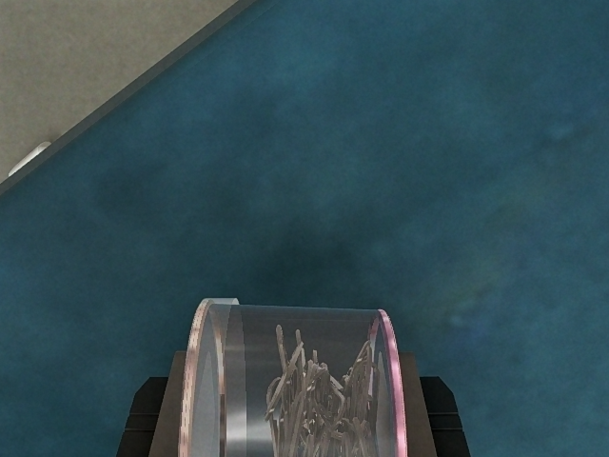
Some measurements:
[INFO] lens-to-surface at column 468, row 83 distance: 146 mm
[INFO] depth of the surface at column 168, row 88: 148 mm
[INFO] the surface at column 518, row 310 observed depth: 173 mm
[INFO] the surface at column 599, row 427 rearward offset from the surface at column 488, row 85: 45 mm
